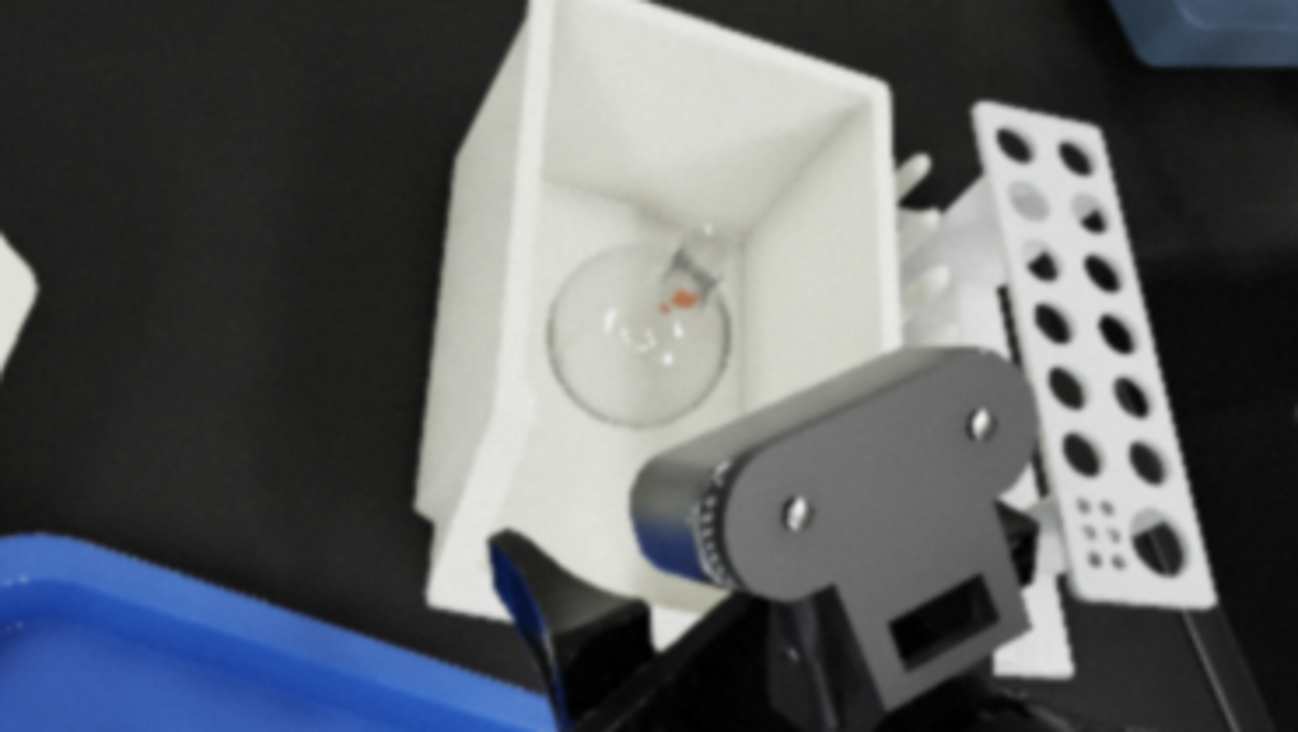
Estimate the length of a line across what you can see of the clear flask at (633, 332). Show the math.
True span ~ 7.4 cm
Opposite edges: (573, 273), (703, 402)
Span in the image = sqrt((703 - 573)**2 + (402 - 273)**2) = 183 px
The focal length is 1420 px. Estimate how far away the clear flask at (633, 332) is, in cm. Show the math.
Depth = focal length * true span / span in the image = 1420 * 7.4 / 183 = 57.4 cm
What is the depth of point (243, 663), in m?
0.504
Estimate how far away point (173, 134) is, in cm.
59.3
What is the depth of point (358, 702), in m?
0.514
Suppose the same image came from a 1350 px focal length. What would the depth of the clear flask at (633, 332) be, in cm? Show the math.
Depth = focal length * true span / span in the image = 1350 * 7.4 / 183 = 54.6 cm
